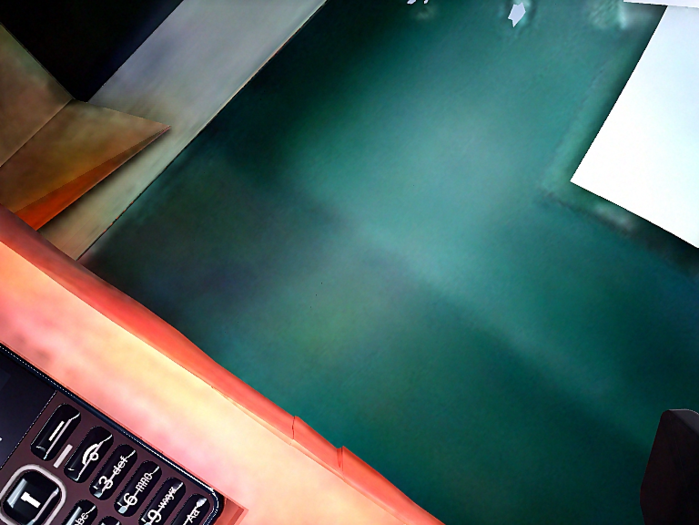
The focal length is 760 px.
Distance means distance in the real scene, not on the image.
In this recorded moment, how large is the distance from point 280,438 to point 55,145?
150 millimetres

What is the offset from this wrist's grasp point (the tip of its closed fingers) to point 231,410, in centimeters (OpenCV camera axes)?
(-2.5, 1.5, 10.0)

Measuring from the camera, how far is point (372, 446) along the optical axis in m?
0.309

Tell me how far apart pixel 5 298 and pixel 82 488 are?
0.050 m

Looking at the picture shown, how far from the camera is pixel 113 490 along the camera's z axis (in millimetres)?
186

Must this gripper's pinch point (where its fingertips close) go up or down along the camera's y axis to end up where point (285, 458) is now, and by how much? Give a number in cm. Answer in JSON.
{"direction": "down", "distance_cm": 2.7}

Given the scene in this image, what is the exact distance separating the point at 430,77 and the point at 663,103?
3.45 inches

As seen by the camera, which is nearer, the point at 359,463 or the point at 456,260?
the point at 359,463

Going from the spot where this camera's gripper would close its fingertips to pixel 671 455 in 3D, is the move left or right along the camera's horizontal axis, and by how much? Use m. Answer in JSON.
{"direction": "right", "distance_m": 0.037}

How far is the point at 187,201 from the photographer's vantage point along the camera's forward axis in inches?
11.81

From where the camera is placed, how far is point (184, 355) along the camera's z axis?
0.643 feet

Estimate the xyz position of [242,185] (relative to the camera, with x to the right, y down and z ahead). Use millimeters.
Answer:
(-42, -30, 299)

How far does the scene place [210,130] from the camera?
0.975 ft

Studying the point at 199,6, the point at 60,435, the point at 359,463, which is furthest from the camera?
the point at 199,6

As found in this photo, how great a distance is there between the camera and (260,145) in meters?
0.298

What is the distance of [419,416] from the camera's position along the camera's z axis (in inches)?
12.11

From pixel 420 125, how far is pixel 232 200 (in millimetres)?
80

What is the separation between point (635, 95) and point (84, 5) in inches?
8.39

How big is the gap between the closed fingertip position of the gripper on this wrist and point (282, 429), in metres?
0.108

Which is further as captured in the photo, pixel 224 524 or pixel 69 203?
pixel 69 203

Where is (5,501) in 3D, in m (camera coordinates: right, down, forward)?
(-0.083, 0.058, 0.184)

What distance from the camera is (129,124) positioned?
28.2cm

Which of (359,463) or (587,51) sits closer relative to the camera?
(359,463)

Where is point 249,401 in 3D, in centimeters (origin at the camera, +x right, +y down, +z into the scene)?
(-2.6, 3.6, 19.8)

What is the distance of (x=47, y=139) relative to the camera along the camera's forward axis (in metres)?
0.268

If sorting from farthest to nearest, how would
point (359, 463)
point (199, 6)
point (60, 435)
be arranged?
1. point (199, 6)
2. point (359, 463)
3. point (60, 435)

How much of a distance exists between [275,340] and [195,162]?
7.7 cm
